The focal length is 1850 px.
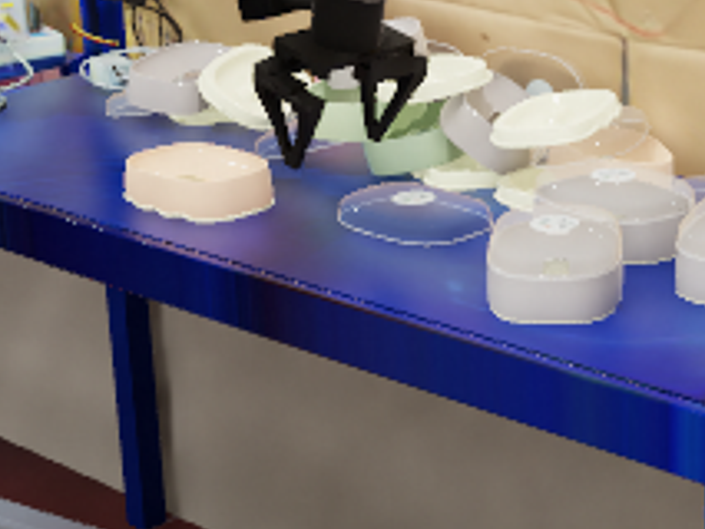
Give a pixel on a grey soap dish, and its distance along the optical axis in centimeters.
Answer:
(143, 84), 185.4 centimeters

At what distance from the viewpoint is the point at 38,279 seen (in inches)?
95.59

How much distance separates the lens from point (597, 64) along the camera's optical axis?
165.6cm

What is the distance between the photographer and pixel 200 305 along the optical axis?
1.49 m

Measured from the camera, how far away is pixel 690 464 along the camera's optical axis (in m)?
1.16

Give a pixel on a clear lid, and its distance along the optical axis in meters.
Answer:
(422,209), 1.499 meters

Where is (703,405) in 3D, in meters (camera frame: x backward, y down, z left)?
(-1.160, 0.088, -0.220)

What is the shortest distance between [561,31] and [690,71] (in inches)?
5.68

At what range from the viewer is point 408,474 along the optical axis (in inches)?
78.86

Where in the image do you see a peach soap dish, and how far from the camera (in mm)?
[236,190], 1565 mm

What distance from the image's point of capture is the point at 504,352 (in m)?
1.26

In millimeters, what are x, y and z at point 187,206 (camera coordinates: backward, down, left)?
(-1564, -49, 139)

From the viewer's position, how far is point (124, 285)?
1556 mm

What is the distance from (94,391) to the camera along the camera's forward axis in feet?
7.88
